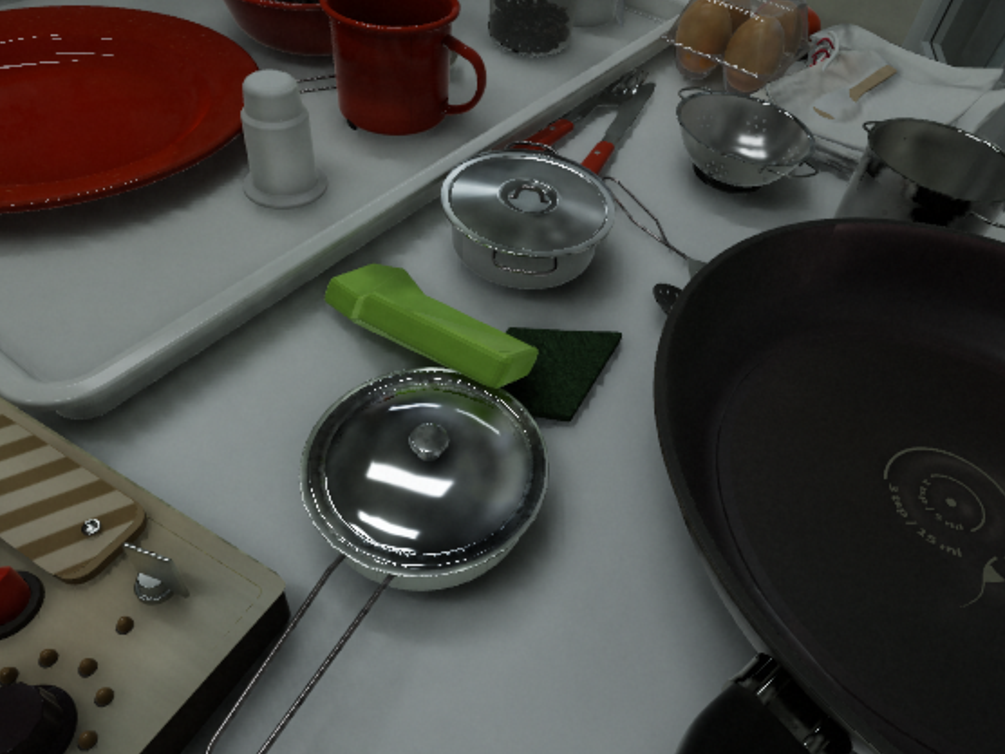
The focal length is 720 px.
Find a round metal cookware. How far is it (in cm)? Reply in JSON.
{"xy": [432, 505], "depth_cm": 27.6}
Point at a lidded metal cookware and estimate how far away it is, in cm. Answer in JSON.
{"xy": [564, 203], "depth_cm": 40.8}
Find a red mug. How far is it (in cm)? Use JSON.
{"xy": [389, 98], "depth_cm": 48.4}
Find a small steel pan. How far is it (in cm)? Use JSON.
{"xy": [407, 579], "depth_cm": 27.2}
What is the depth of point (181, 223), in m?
0.418
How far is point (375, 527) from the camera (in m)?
0.271
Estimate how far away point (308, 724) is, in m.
0.248
